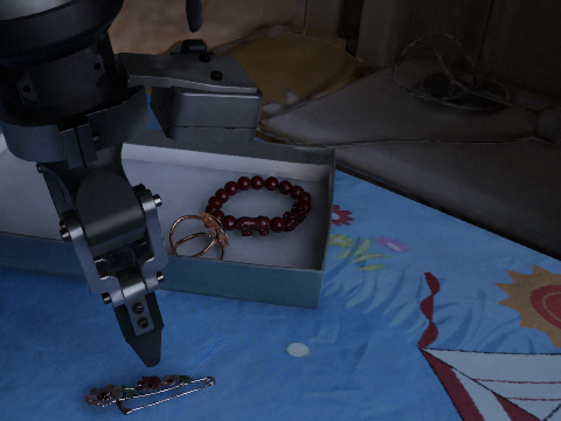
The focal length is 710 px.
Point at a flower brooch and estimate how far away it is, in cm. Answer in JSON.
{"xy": [112, 392], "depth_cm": 40.7}
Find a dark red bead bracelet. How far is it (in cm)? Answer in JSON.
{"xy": [303, 208], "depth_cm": 56.1}
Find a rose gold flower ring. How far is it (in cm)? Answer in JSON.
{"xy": [216, 232], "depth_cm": 50.8}
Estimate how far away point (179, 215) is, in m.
0.570
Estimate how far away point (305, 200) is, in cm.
57.3
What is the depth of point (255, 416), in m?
0.405
